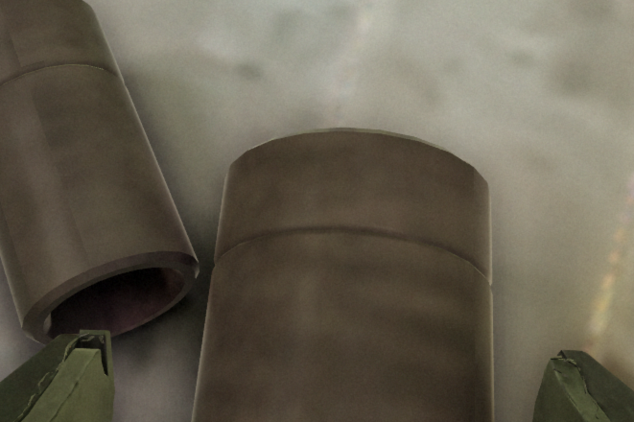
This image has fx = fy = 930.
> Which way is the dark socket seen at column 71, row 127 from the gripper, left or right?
Left
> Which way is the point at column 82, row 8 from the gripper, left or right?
Left
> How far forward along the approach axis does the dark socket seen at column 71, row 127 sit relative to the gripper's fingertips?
2.5 centimeters
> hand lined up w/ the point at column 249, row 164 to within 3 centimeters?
Yes
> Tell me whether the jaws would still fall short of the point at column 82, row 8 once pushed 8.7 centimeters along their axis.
No
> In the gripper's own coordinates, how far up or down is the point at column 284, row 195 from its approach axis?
Up 1.7 centimeters
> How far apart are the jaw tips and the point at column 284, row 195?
2.1 centimeters
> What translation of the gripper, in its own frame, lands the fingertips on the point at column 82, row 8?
Left 3.3 centimeters, up 2.3 centimeters, forward 4.6 centimeters
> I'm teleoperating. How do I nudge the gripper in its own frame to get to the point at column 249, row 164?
Left 0.8 centimeters, up 1.7 centimeters, forward 1.7 centimeters
